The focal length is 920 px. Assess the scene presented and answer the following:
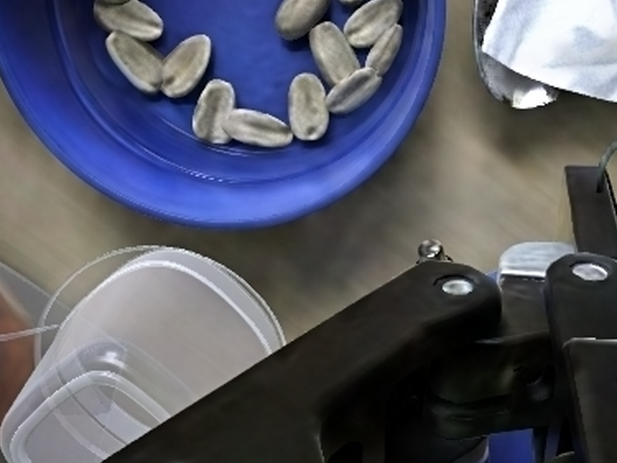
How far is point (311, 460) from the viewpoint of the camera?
0.293 ft

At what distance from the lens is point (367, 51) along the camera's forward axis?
257mm

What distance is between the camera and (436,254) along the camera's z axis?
196 mm

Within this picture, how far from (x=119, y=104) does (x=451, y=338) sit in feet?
0.572

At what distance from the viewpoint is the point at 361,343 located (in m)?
0.106

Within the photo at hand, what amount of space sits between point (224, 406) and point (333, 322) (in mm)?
19

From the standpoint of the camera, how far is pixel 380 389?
10.5cm

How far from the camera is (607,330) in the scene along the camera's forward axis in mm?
108

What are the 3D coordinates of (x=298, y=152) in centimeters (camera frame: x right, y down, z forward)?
(-0.3, -2.3, 26.8)

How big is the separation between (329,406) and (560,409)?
2.6cm

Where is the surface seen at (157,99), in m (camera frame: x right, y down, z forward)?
(-0.043, -0.038, 0.271)

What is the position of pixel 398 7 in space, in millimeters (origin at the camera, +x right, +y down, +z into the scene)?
(25, -61, 248)

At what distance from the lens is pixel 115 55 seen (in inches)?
10.38

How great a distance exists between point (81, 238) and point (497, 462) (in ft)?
0.485

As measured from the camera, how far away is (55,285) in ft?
0.985

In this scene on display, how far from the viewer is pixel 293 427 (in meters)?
0.094
